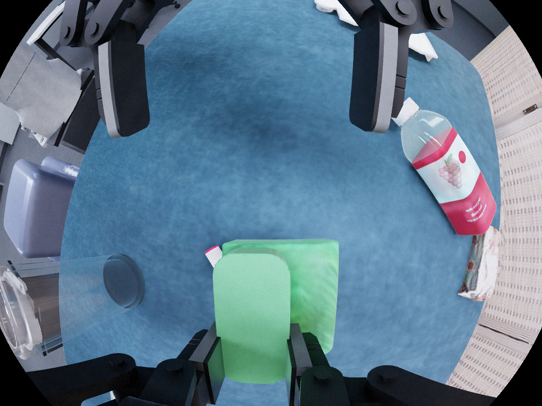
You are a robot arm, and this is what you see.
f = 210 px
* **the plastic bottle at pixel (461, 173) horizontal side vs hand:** right
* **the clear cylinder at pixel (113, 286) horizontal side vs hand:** left
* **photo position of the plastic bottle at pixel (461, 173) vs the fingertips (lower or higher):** higher
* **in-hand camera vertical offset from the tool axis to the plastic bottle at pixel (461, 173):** 10.7 cm up
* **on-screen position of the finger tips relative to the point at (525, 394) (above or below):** above
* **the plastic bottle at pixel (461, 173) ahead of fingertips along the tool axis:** 6.5 cm
